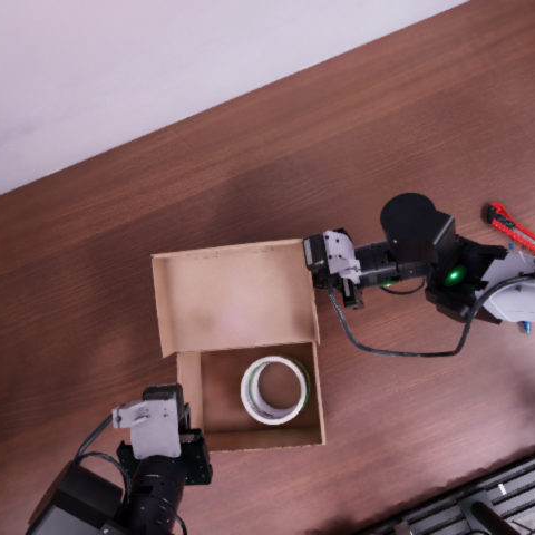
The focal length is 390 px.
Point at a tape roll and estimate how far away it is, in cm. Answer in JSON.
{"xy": [292, 412], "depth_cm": 53.3}
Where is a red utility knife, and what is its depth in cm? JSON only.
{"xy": [532, 241], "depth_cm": 63.6}
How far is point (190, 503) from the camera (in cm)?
59.9
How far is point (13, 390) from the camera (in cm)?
65.4
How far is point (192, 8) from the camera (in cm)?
53.5
